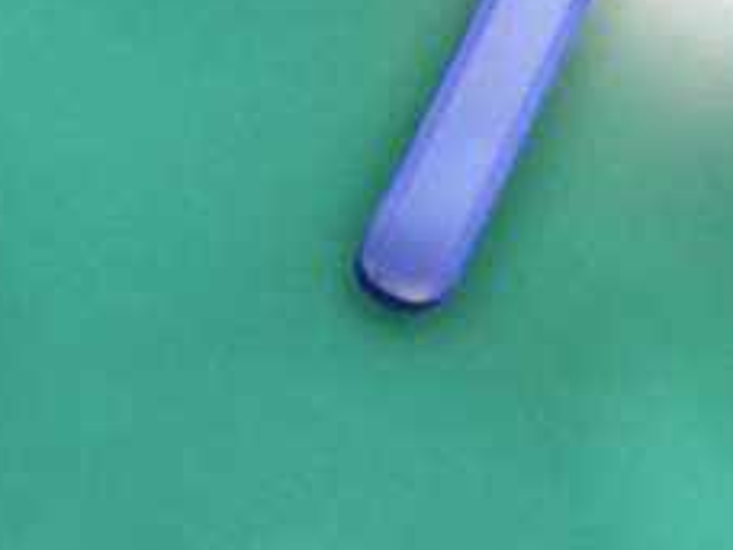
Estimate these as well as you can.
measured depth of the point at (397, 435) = 222 mm
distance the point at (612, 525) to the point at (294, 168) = 80 mm
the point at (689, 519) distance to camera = 225 mm
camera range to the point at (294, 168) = 232 mm
